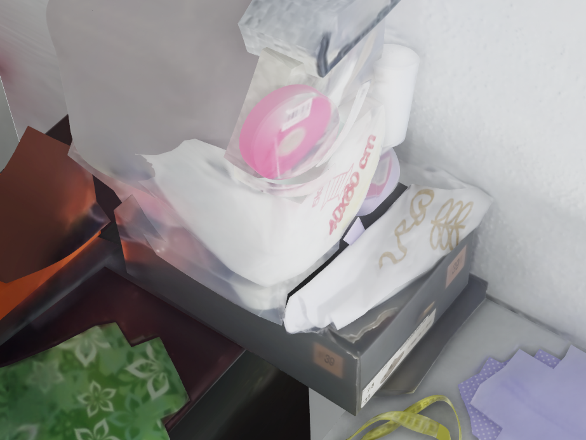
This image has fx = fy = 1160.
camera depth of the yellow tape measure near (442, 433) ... 1.253 meters
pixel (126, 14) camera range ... 1.132 meters
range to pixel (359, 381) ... 1.221 meters
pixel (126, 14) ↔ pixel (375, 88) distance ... 0.262 meters
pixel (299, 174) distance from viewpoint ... 1.093 meters
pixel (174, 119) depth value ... 1.151 meters
